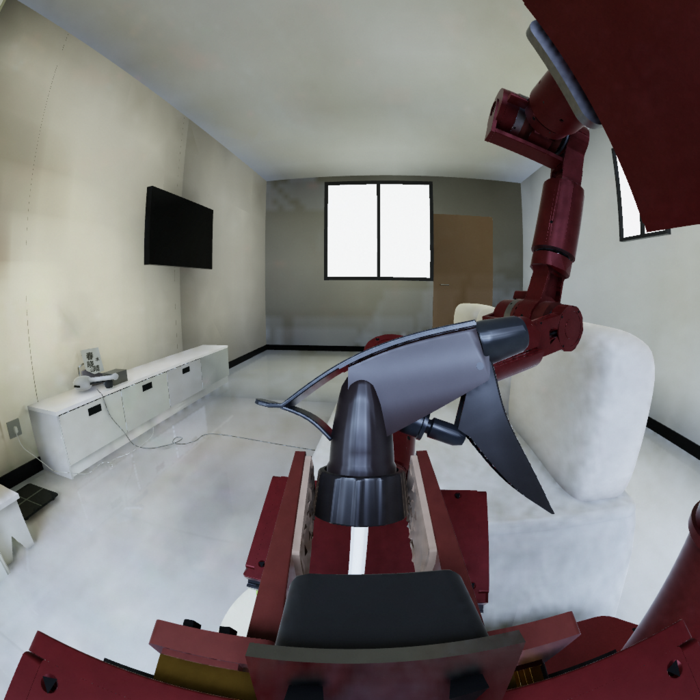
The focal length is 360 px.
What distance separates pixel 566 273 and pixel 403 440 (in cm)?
39.9

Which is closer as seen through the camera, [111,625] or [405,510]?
[405,510]

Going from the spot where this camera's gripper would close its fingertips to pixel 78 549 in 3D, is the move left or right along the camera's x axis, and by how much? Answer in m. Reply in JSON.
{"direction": "left", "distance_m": 1.040}

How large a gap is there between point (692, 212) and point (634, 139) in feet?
0.294

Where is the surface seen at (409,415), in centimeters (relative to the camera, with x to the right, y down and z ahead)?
(1.9, 2.1, 11.1)

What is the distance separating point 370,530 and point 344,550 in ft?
0.065

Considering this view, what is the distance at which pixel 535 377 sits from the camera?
1028 mm

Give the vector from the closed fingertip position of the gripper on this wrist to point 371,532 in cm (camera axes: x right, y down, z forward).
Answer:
(0.9, 6.4, 7.6)

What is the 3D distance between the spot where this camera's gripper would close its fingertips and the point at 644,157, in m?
0.369

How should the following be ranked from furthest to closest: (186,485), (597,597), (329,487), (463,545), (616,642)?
(186,485) > (597,597) > (616,642) > (463,545) > (329,487)

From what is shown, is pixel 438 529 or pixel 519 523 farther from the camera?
pixel 519 523

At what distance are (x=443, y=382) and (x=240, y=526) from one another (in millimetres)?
1445

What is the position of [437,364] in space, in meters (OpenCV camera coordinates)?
(0.028, 0.005, 0.112)

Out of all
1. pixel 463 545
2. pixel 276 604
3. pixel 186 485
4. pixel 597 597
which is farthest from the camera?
pixel 186 485

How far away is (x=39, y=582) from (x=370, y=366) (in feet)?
4.813

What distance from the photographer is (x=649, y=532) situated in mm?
995

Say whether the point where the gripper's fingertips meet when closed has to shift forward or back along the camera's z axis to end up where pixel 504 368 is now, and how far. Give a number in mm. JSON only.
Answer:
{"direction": "forward", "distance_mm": 250}

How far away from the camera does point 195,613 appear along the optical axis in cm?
80.7

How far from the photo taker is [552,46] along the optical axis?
264 millimetres

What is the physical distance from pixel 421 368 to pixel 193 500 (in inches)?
65.30

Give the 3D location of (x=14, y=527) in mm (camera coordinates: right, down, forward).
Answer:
(-1260, 665, 812)

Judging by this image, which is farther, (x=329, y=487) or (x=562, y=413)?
(x=562, y=413)

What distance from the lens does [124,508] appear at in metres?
1.281

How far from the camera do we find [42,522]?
1032mm

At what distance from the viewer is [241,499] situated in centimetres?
148.5

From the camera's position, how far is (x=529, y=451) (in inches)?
39.92

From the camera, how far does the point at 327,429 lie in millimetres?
117
